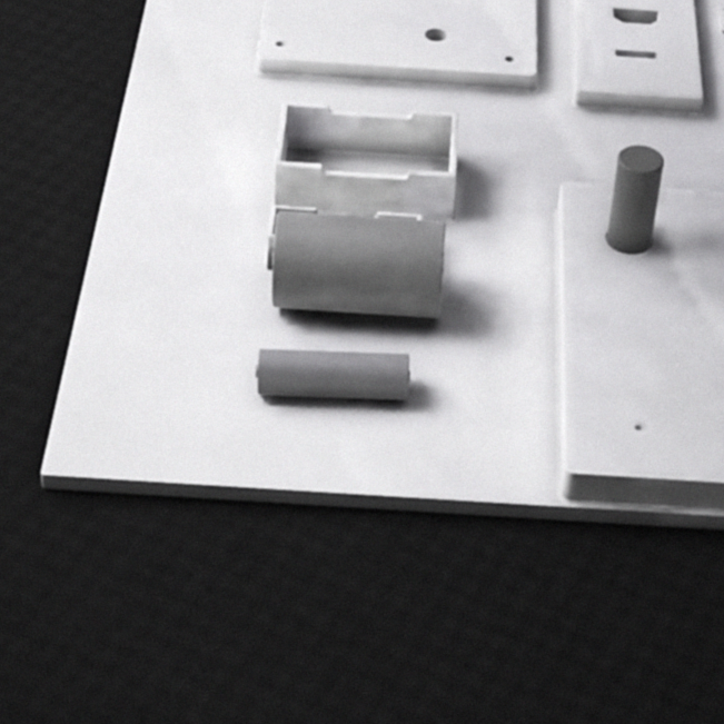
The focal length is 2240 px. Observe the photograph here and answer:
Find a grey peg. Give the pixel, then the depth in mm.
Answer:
(643, 190), 770 mm

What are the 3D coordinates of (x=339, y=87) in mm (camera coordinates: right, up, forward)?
(-9, 107, 879)

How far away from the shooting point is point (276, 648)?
0.68 m

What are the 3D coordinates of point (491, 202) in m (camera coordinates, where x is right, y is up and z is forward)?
(0.048, 0.059, 0.829)

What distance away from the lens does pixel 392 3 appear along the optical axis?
0.91 meters

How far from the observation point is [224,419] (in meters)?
0.74

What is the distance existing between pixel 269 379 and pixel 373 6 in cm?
22.7

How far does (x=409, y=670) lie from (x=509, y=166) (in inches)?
9.58

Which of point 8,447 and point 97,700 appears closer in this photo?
point 97,700

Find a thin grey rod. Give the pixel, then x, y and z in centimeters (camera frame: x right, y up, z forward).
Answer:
(269, 372), at (-3.0, -0.3, 73.9)

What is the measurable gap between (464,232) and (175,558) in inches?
7.20

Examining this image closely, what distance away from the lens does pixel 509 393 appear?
2.472 ft

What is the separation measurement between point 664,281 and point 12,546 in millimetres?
242

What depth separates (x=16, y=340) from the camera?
77.5 cm

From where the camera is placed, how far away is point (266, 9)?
2.959ft

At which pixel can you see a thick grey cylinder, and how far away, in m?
(367, 265), 0.758 m

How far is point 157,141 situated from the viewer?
84.9cm

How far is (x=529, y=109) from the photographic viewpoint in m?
0.87

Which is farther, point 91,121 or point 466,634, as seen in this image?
point 91,121
